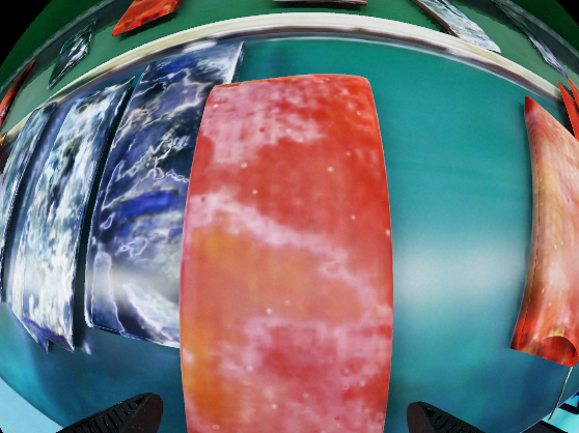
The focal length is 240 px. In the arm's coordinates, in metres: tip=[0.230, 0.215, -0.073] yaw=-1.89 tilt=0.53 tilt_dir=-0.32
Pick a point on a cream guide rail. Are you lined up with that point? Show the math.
Cream guide rail: pixel (421, 34)
Going straight down, the gripper lands at: (285, 366)
Gap right in the picture ≈ 0.106 m
Gap up in the picture ≈ 0.232 m
Picture right, in the arm's axes = (cos(yaw), sin(yaw)) = (cos(-1.89), sin(-1.89)) = (-0.314, -0.949)
Picture up, in the arm's axes = (-sin(yaw), cos(yaw)) = (0.949, -0.314)
Move = gap right * picture right + gap up * picture up = 0.106 * (-0.314, -0.949) + 0.232 * (0.949, -0.314) = (0.187, -0.173) m
Target = tip + move = (0.230, 0.215) + (0.187, -0.173) = (0.417, 0.042) m
Length of the move = sqrt(0.187^2 + (-0.173)^2) = 0.255 m
Lined up (within 0.02 m)? 0.255 >= 0.02, so no
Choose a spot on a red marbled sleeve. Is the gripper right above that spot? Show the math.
Red marbled sleeve: pixel (283, 189)
Going straight down, the gripper lands at: (285, 366)
Gap right in the picture ≈ 0.001 m
Gap up in the picture ≈ 0.075 m
Picture right, in the arm's axes = (cos(yaw), sin(yaw)) = (cos(-1.89), sin(-1.89)) = (-0.314, -0.949)
Picture up, in the arm's axes = (-sin(yaw), cos(yaw)) = (0.949, -0.314)
Move = gap right * picture right + gap up * picture up = 0.001 * (-0.314, -0.949) + 0.075 * (0.949, -0.314) = (0.071, -0.024) m
Target = tip + move = (0.230, 0.215) + (0.071, -0.024) = (0.301, 0.191) m
Length of the move = sqrt(0.071^2 + (-0.024)^2) = 0.075 m
Lined up (within 0.02 m)? 0.075 >= 0.02, so no
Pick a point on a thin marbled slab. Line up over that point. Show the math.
Thin marbled slab: pixel (460, 29)
Going straight down, the gripper lands at: (285, 366)
Gap right in the picture ≈ 0.168 m
Gap up in the picture ≈ 0.279 m
Picture right, in the arm's axes = (cos(yaw), sin(yaw)) = (cos(-1.89), sin(-1.89)) = (-0.314, -0.949)
Picture up, in the arm's axes = (-sin(yaw), cos(yaw)) = (0.949, -0.314)
Move = gap right * picture right + gap up * picture up = 0.168 * (-0.314, -0.949) + 0.279 * (0.949, -0.314) = (0.212, -0.247) m
Target = tip + move = (0.230, 0.215) + (0.212, -0.247) = (0.442, -0.032) m
Length of the move = sqrt(0.212^2 + (-0.247)^2) = 0.326 m
Already lined up (within 0.02 m)? 0.326 >= 0.02, so no
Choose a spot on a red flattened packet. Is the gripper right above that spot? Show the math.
Red flattened packet: pixel (161, 11)
Going straight down, the gripper lands at: (285, 366)
Gap right in the picture ≈ -0.141 m
Gap up in the picture ≈ 0.302 m
Picture right, in the arm's axes = (cos(yaw), sin(yaw)) = (cos(-1.89), sin(-1.89)) = (-0.314, -0.949)
Picture up, in the arm's axes = (-sin(yaw), cos(yaw)) = (0.949, -0.314)
Move = gap right * picture right + gap up * picture up = -0.141 * (-0.314, -0.949) + 0.302 * (0.949, -0.314) = (0.331, 0.039) m
Target = tip + move = (0.230, 0.215) + (0.331, 0.039) = (0.561, 0.254) m
Length of the move = sqrt(0.331^2 + 0.039^2) = 0.333 m
Lined up (within 0.02 m)? 0.333 >= 0.02, so no
